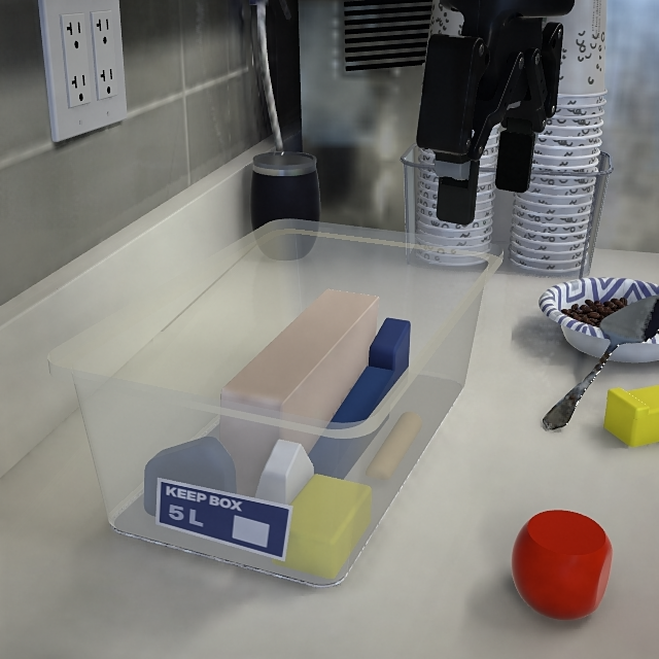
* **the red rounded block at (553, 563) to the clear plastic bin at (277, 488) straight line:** 152 mm.
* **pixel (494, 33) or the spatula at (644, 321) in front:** Pixel (494, 33).
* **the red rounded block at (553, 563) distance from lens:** 484 mm.
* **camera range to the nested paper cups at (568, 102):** 943 mm.
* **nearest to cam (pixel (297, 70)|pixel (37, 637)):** Pixel (37, 637).
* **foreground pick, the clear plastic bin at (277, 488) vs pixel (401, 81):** The clear plastic bin at (277, 488).
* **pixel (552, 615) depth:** 497 mm.
